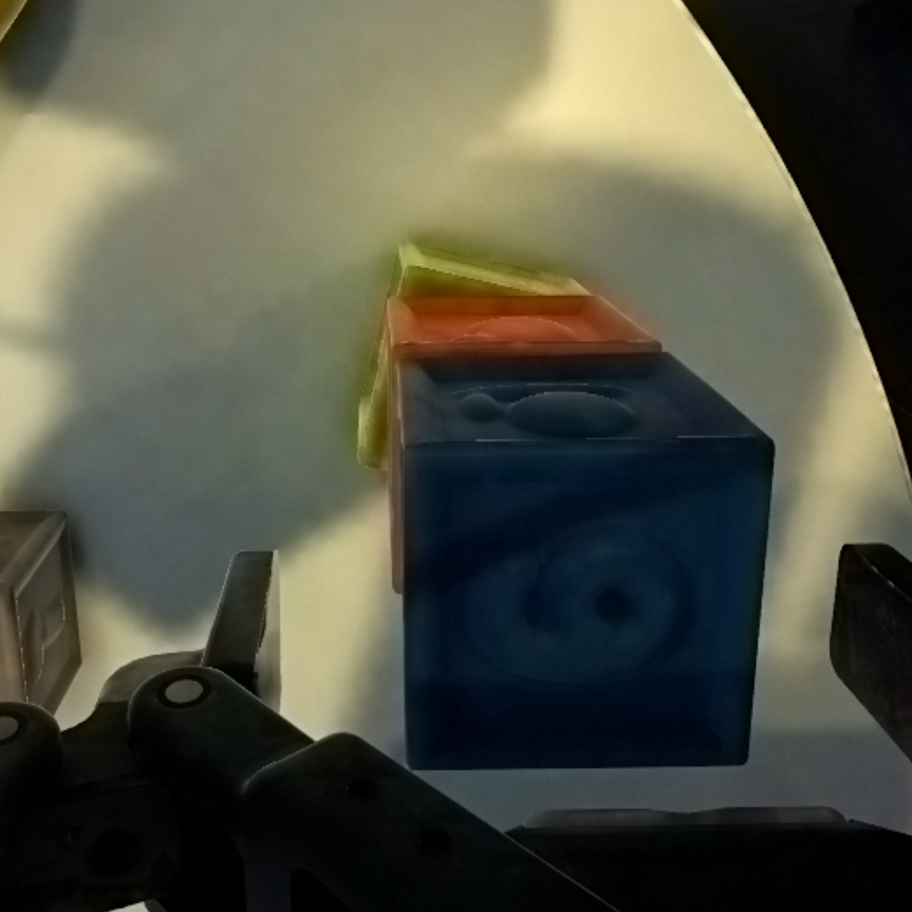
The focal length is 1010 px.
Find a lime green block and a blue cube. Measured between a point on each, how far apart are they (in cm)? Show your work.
Lime green block: at (431, 277), depth ≈ 24.9 cm
Blue cube: at (519, 475), depth ≈ 14.9 cm
Offset across the image ≈ 3.8 cm
Depth offset = 24.9 − 14.9 = 10.0 cm
Total distance = √(offset across the image² + depth offset²) = √(3.8² + 10.0²) = 10.7 cm
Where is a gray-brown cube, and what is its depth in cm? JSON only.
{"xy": [13, 618], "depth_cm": 27.1}
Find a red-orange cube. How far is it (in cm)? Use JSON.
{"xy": [491, 322], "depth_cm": 22.6}
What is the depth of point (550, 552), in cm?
15.3
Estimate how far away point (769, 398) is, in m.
0.312
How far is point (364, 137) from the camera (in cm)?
29.4
